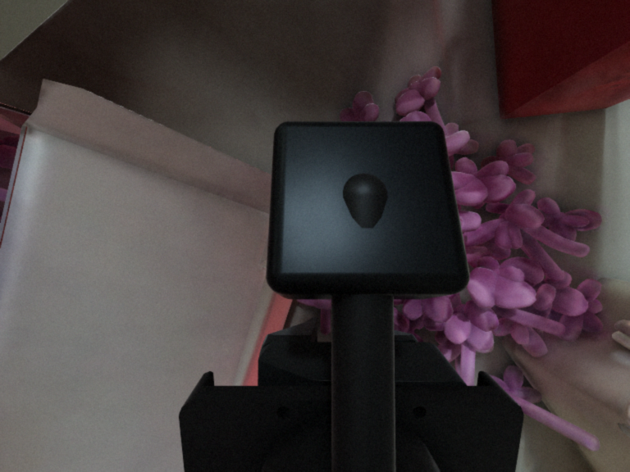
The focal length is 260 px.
depth at the spot at pixel [517, 331]: 168 mm
lens-to-spot at pixel [599, 23] distance: 109 mm
closer to camera (the spot at pixel [164, 328] vs the spot at pixel [418, 148]): the spot at pixel [418, 148]
distance from the spot at pixel [558, 303] to the spot at pixel [236, 190]: 199 mm
distance camera to the spot at pixel [558, 303]: 150 mm
the spot at pixel [236, 190] distance to camera: 152 mm
the spot at pixel [556, 78] depth from viewpoint: 133 mm
